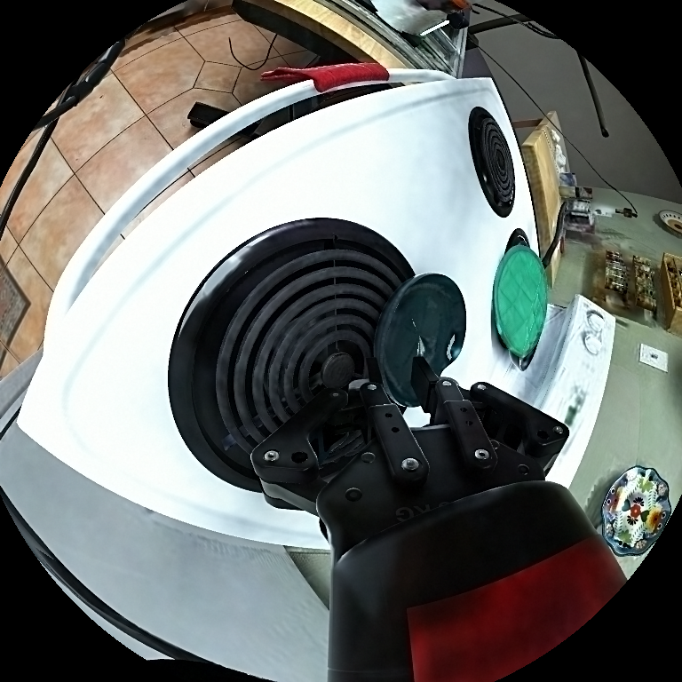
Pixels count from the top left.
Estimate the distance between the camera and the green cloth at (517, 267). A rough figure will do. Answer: 34 cm
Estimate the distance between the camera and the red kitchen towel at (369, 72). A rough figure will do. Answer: 19 cm
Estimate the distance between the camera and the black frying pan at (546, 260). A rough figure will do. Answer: 37 cm
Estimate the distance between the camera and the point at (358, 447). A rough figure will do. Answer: 24 cm
